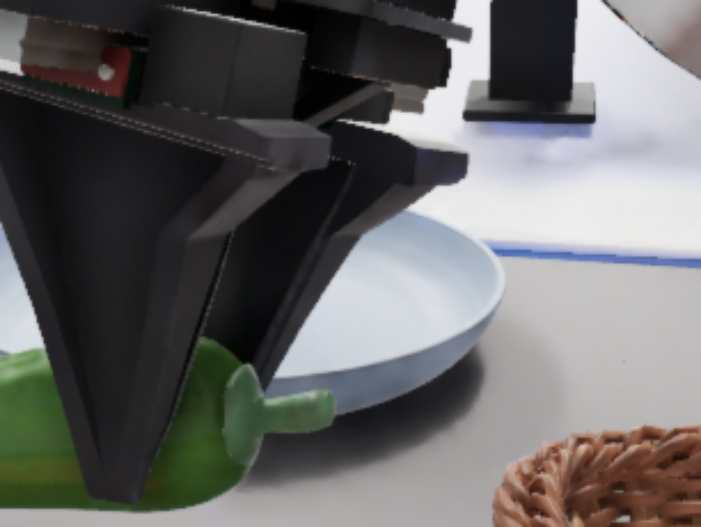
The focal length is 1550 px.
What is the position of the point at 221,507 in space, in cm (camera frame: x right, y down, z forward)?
(-3.7, 6.9, 43.5)

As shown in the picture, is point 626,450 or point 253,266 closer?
point 253,266

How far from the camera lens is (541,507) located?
0.303 metres

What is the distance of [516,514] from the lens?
0.988 ft

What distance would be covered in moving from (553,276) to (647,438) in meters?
0.288

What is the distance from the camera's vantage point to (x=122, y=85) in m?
0.235

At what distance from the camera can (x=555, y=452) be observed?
1.087ft

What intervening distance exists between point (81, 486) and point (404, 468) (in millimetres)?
185

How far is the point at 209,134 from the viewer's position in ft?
0.766

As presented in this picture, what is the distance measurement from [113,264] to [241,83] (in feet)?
0.167

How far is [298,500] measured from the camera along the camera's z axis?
440mm

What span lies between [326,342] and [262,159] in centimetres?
30.9

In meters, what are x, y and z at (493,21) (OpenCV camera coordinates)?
(0.070, -0.120, 0.779)

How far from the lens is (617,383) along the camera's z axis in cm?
52.3

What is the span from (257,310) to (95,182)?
5.1cm

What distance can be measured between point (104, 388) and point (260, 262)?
46mm

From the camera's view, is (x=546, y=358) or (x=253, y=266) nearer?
(x=253, y=266)

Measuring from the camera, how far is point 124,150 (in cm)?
26.5

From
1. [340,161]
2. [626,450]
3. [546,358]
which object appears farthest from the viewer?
[546,358]

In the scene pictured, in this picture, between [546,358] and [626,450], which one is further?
[546,358]

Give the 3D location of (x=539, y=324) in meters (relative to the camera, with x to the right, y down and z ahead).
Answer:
(0.069, 0.022, 0.573)

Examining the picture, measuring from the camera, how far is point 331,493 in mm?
444

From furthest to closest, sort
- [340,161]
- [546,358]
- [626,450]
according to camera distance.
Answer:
[546,358] → [626,450] → [340,161]
